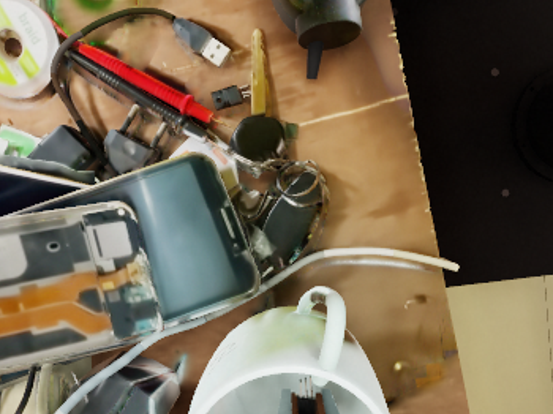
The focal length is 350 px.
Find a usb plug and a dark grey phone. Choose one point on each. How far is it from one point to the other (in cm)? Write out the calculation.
Usb plug: pixel (188, 33), depth ~ 20.0 cm
Dark grey phone: pixel (217, 269), depth ~ 19.6 cm
Gap across the image ~ 13.4 cm
Depth gap = 20.0 - 19.6 = 0.4 cm
Total distance = sqrt(gap across the image**2 + depth gap**2) = sqrt(13.4**2 + 0.4**2) = 13.4 cm
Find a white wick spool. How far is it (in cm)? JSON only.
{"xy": [27, 16], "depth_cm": 19.6}
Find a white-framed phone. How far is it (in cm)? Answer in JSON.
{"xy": [0, 190], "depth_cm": 18.5}
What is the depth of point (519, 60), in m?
0.57
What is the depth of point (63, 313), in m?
0.18
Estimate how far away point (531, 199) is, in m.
0.58
